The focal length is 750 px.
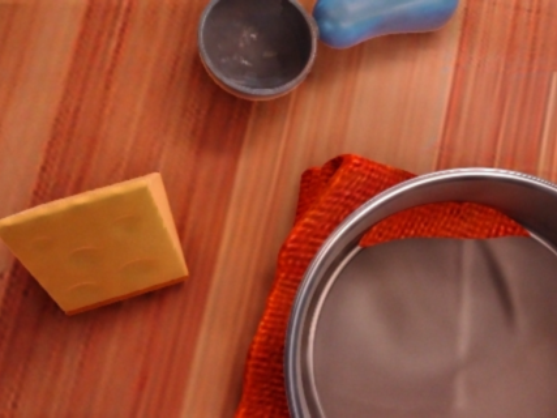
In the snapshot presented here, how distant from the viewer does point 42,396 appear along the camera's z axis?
0.220 meters

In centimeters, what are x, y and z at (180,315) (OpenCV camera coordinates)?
(-2.9, 3.2, 22.6)

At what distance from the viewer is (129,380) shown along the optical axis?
0.222 m

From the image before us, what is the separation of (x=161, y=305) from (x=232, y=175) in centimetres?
4.5

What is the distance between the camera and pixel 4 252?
0.751ft

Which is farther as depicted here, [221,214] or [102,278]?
[221,214]

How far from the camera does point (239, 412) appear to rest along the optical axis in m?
0.213

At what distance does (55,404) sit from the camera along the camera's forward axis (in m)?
0.220

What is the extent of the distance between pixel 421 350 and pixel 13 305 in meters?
0.122

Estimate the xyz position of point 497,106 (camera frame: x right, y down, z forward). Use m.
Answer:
(0.070, -0.033, 0.241)

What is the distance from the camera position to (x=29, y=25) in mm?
245

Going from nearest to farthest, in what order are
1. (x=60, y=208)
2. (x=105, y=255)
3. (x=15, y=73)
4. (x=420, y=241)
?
(x=60, y=208), (x=105, y=255), (x=420, y=241), (x=15, y=73)

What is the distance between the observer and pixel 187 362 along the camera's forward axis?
0.223m

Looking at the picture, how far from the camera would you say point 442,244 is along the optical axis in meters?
0.220

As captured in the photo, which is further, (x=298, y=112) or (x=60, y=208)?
(x=298, y=112)

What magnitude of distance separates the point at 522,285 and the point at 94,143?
0.137 metres

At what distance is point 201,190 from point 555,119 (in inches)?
4.48
